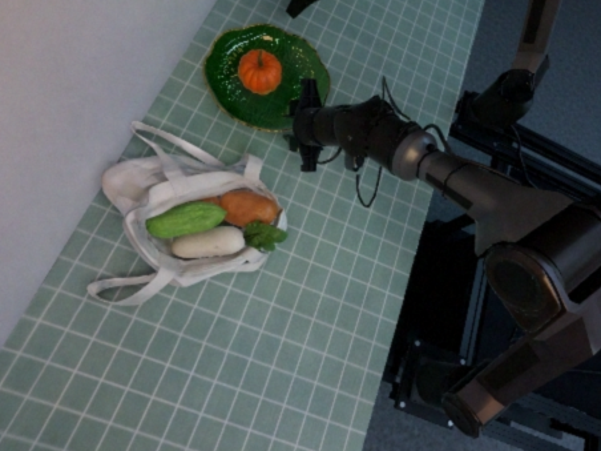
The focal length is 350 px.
which nearer the white cloth bag at [140, 188] or the orange pumpkin at [263, 72]: the white cloth bag
the orange-brown vegetable at [263, 209] observed depth: 22 inches
viewer distance to the white radish at [221, 241]: 22 inches
the white radish at [221, 241] distance from the point at [100, 321]: 9 inches
